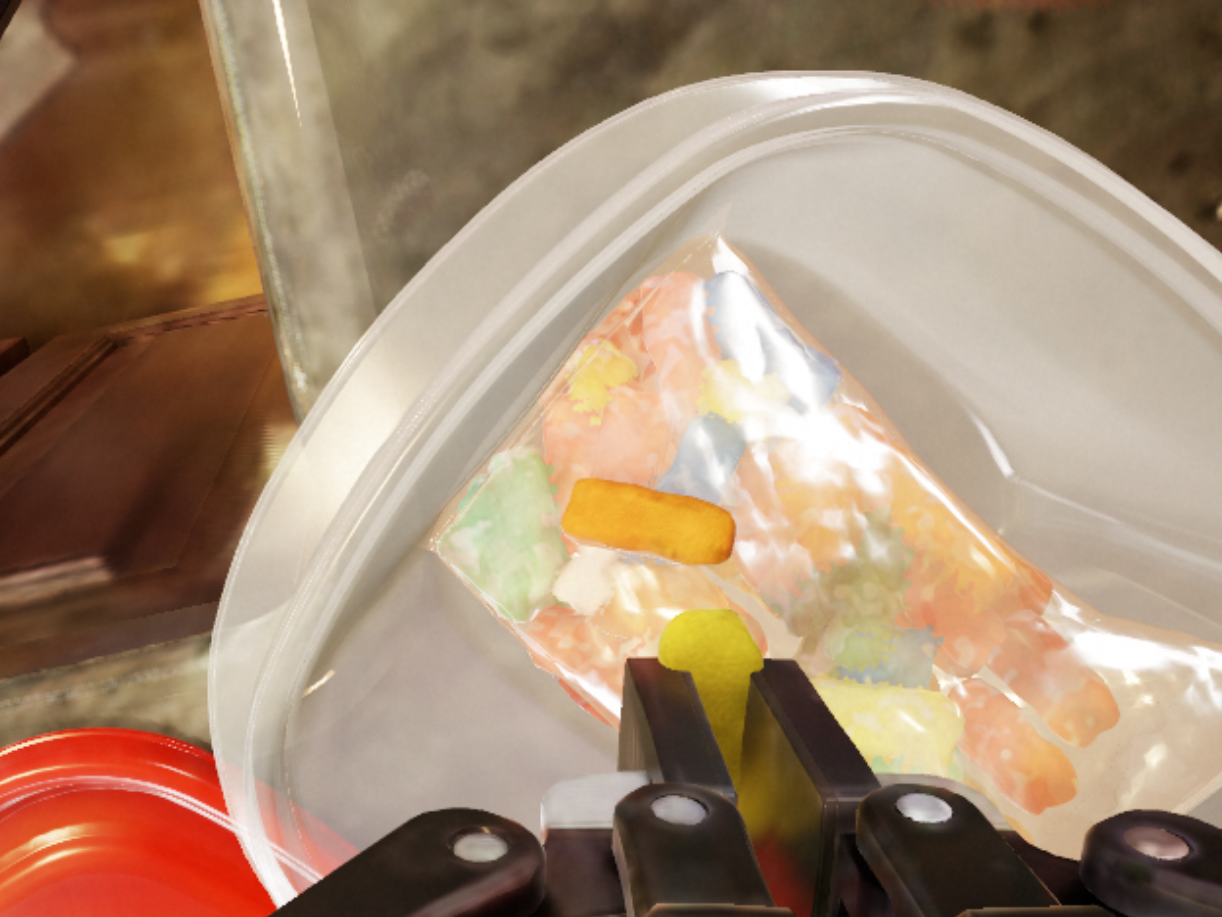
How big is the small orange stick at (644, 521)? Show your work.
Actual size: about 3.0 cm
Opposite edges: (566, 506), (734, 539)
Size in pixels = sqrt((734 - 566)^2 + (539 - 506)^2) = 171 px
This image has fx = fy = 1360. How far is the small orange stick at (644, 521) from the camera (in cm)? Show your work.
Depth = focal length * actual size / size in pixels = 1360 * 3.0 / 171 = 23.9 cm
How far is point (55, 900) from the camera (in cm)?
28.4
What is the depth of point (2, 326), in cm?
116.0
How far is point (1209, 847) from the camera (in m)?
0.117
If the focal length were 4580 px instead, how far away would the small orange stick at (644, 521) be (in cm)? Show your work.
Depth = focal length * actual size / size in pixels = 4580 * 3.0 / 171 = 80.4 cm
